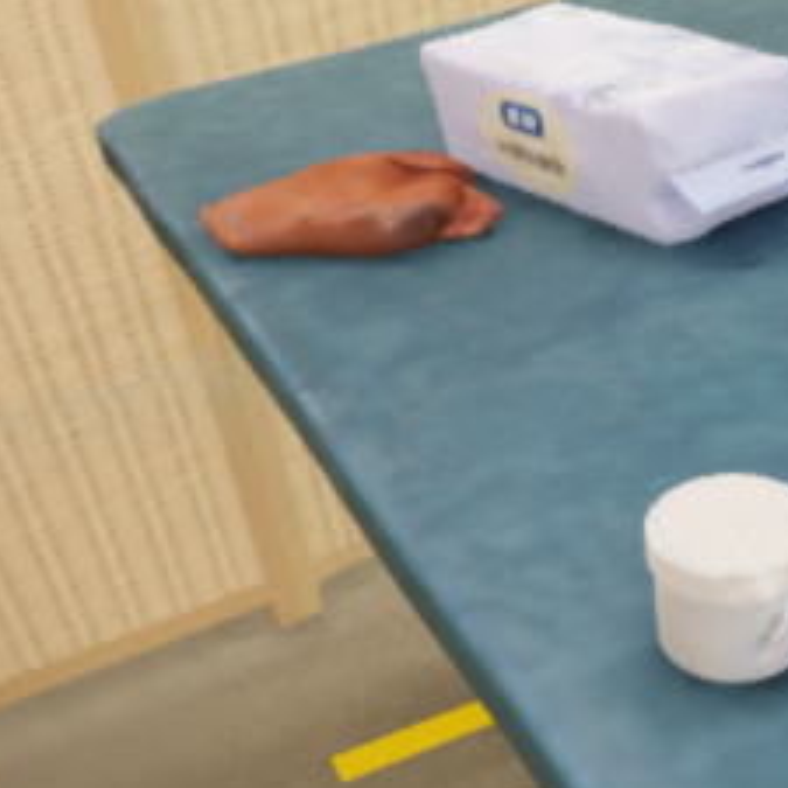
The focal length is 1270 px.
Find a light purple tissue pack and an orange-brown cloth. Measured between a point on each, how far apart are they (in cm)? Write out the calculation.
Light purple tissue pack: pixel (705, 134), depth ≈ 64.3 cm
Orange-brown cloth: pixel (274, 215), depth ≈ 71.0 cm
Difference across the image ≈ 23.3 cm
Depth difference = 71.0 - 64.3 = 6.7 cm
Straight-line distance = √(difference across the image² + depth difference²) = √(23.3² + 6.7²) = 24.2 cm
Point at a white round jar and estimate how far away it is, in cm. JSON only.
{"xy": [726, 660], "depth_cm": 39.4}
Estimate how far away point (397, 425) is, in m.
0.55
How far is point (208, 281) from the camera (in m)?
0.71
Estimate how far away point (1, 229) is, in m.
1.30
